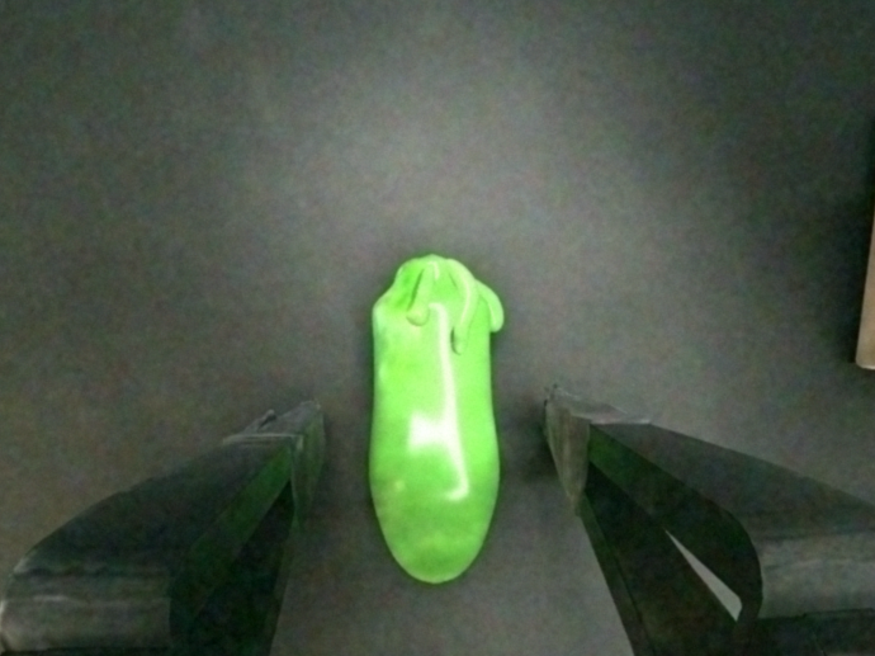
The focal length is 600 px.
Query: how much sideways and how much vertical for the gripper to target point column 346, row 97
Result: Adjust 2cm to the left and 6cm up.
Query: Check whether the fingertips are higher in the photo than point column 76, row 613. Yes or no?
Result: Yes.
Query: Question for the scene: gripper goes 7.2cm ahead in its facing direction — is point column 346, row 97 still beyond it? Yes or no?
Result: No
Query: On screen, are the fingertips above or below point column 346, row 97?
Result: In the 2D image, the fingertips are below point column 346, row 97.
